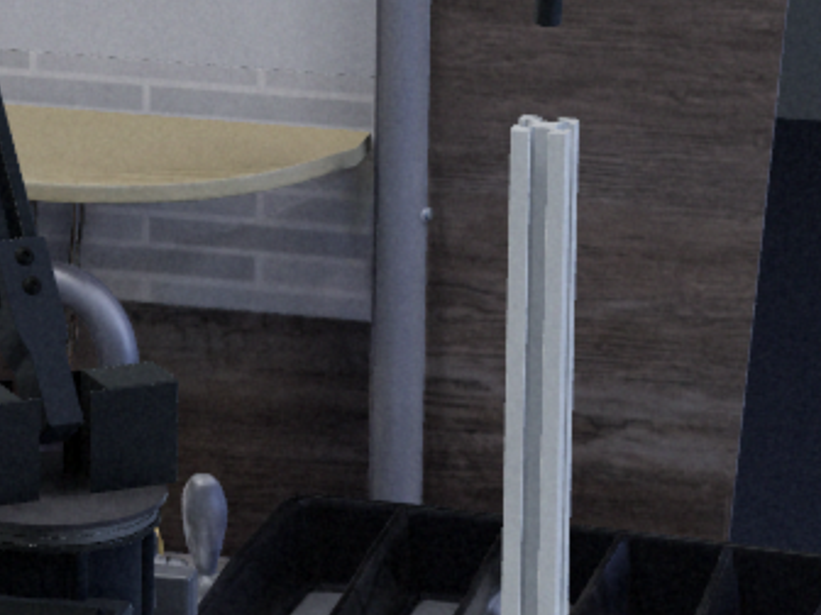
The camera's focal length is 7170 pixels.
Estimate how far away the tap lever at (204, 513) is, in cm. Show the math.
Actual size: about 5.3 cm
Opposite edges: (204, 474), (204, 575)
Size in the image = 575 - 474 = 101 px
Depth = focal length * actual size / size in the image = 7170 * 5.3 / 101 = 376.2 cm
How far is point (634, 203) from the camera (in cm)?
363.2
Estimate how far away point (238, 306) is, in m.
3.714
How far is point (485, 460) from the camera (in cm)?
369.8
